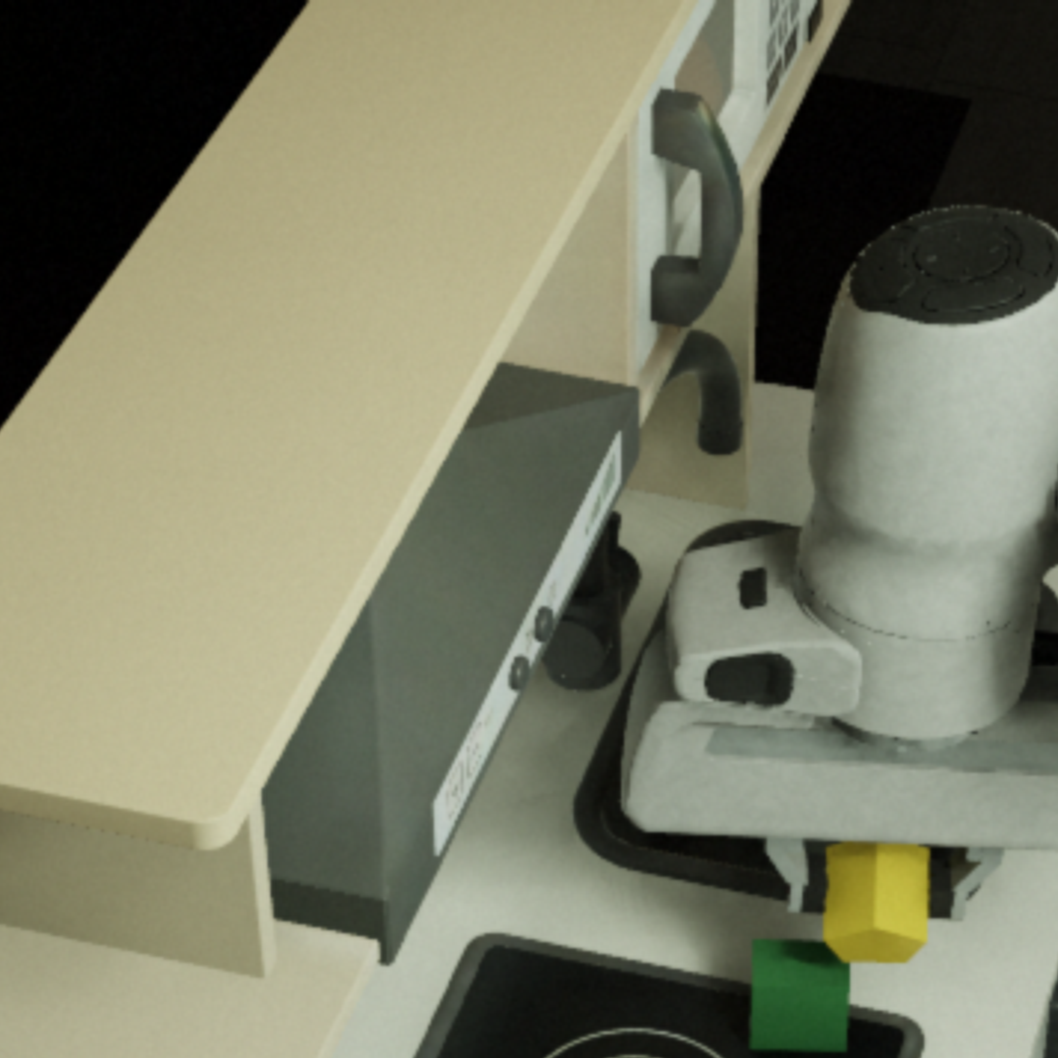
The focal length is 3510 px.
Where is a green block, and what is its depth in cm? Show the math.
Position in the image: (783, 1005)
Edges: (798, 1048), (802, 939)
Size in pixels = √((802 - 798)² + (1048 - 939)²) = 109 px
Real size ≈ 4.4 cm
Depth = focal length × real size / size in pixels = 3510 × 4.4 / 109 = 141.7 cm
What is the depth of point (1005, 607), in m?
1.224
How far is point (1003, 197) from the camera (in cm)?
288.9
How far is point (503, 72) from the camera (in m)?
1.179
